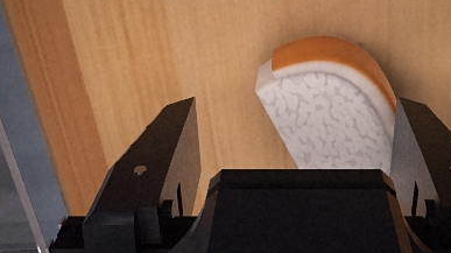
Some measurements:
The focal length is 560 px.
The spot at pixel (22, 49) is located 3.7 inches from the end effector's fingertips.
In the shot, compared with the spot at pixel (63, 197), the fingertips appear higher.
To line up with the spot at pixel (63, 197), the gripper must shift left.
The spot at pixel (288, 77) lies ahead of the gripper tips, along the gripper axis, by 0.4 inches.
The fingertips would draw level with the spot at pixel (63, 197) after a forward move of 1.2 inches.
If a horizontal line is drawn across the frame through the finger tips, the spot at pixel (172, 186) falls below it.
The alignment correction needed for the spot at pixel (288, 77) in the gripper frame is 0.1 inches left and 0.5 inches up.
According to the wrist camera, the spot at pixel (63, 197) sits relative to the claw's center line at 1.8 inches down.
